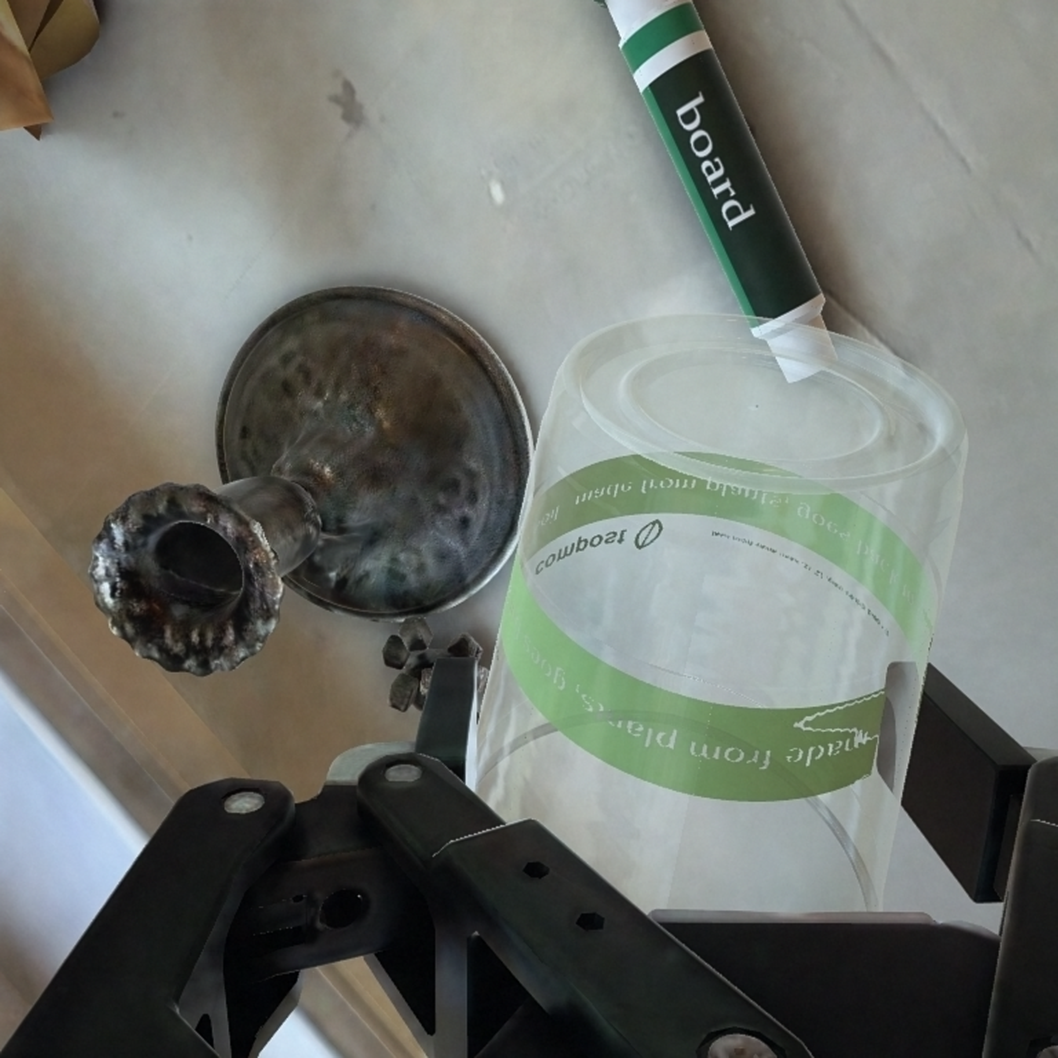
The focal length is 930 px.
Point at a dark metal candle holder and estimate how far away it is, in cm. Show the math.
Pixel: (351, 394)
Opposite edges: (216, 421), (451, 607)
Span in the image = √((451 − 216)² + (607 − 421)²) = 300 px
Actual span ≈ 8.6 cm
Depth = focal length × actual span ÷ span in the image = 930 × 8.6 ÷ 300 = 26.7 cm
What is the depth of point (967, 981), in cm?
8.6
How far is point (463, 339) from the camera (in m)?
0.24
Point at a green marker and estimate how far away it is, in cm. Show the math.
Pixel: (758, 284)
Opposite edges: (682, 180), (756, 147)
Span in the image = √((756 − 682)² + (180 − 147)²) = 81 px
Actual span ≈ 1.7 cm
Depth = focal length × actual span ÷ span in the image = 930 × 1.7 ÷ 81 = 19.5 cm
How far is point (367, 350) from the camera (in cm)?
24.1
